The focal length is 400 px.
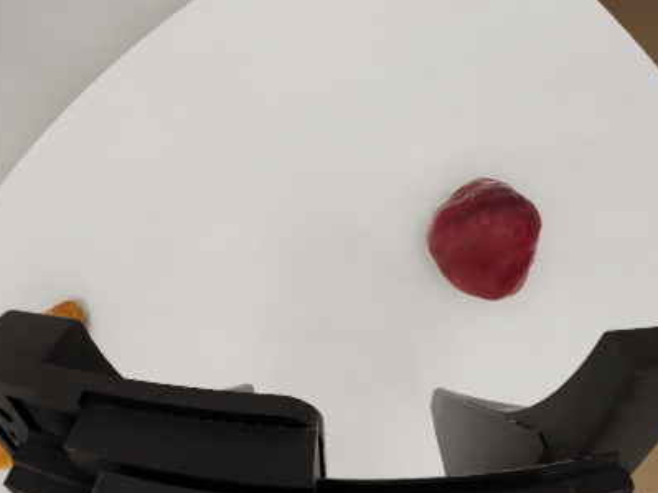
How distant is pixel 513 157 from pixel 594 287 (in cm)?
11.8

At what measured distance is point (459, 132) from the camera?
30.4cm

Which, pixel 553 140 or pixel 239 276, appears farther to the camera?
pixel 239 276

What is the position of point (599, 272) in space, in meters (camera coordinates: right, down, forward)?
(0.198, 0.019, 0.250)

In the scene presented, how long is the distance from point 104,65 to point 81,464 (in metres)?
0.631

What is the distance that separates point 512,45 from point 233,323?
1.138 ft

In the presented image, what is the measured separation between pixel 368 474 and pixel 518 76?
0.347 m

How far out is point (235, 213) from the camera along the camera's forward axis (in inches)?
14.06

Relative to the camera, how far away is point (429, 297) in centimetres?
29.0

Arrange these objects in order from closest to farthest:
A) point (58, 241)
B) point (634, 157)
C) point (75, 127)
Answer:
point (634, 157) < point (58, 241) < point (75, 127)

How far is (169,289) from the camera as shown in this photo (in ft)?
1.207

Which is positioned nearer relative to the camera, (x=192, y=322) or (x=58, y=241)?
(x=192, y=322)

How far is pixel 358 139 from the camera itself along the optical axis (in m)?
0.331

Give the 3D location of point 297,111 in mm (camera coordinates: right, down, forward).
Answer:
(-30, -124, 356)

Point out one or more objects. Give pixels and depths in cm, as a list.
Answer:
- dark red apple (488, 254): 22.1 cm

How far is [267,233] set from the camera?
342 millimetres

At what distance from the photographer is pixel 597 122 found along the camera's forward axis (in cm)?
26.7

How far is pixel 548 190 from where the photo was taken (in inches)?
10.76
